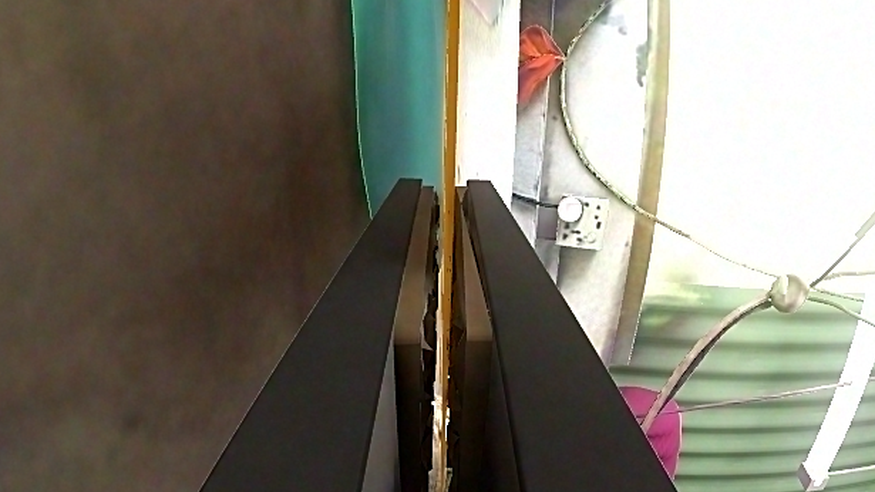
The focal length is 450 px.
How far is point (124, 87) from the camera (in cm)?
8.3
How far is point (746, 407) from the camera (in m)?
0.791
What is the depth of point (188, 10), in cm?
9.8
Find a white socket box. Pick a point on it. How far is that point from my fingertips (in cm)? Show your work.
Where the fingertips would meet: pixel (443, 251), depth ≈ 7.9 cm
White socket box: pixel (576, 232), depth ≈ 74.6 cm
Ahead = object depth − fingertip depth = 74.6 − 7.9 = 66.7 cm
Right of the fingertips ≈ 23.1 cm
Down from the fingertips ≈ 7.2 cm
Distance = √(ahead² + right² + down²) = √(66.7² + 23.1² + 7.2²) = 71.0 cm
